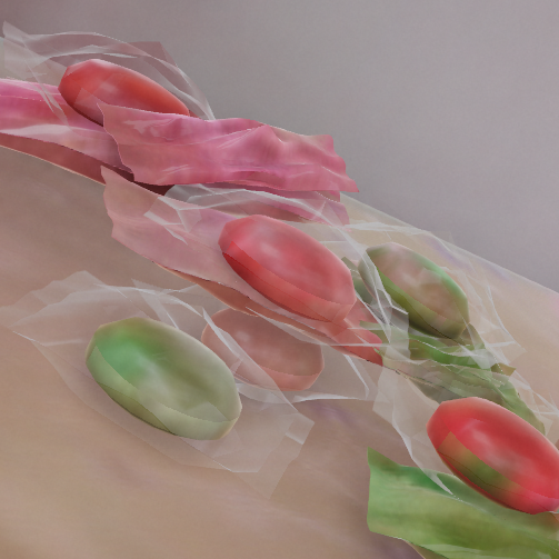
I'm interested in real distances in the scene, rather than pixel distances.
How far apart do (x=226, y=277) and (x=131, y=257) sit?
0.053 meters

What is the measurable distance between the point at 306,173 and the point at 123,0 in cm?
13.9

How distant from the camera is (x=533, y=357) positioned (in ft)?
0.949

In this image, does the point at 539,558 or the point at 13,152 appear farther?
the point at 13,152

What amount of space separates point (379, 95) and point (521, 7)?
2.45 inches

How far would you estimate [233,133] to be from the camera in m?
0.165

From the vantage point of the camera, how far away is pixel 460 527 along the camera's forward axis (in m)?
0.132

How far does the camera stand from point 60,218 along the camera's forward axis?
0.634 ft

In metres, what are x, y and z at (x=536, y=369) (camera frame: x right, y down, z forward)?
(0.085, 0.030, 0.279)

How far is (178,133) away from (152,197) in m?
0.012

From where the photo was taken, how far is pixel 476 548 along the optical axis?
0.426 ft

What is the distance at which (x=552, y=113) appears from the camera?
0.351 meters

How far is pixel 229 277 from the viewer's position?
14.8 cm

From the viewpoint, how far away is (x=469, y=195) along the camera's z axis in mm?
360

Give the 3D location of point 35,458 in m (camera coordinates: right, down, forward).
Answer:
(-0.033, 0.025, 0.123)
